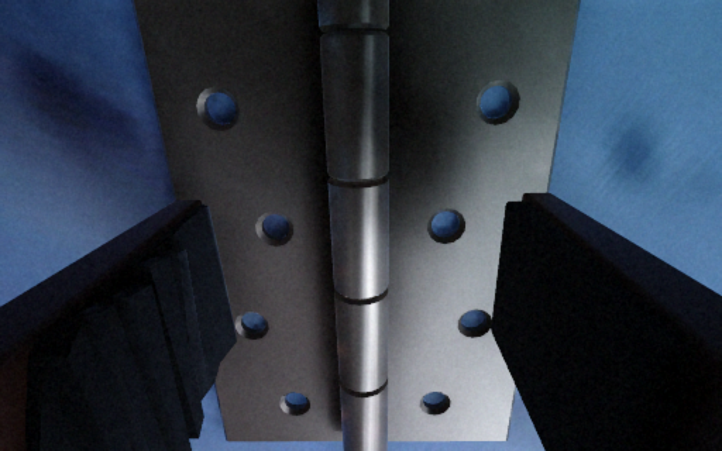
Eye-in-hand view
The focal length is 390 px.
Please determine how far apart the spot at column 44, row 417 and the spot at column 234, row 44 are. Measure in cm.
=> around 6.1 cm
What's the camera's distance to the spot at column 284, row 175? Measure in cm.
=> around 7.8 cm
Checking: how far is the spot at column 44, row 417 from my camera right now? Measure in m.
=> around 0.031 m
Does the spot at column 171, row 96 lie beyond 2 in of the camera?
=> yes
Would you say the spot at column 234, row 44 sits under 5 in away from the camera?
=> yes
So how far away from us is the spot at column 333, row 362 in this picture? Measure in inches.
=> around 3.8 in
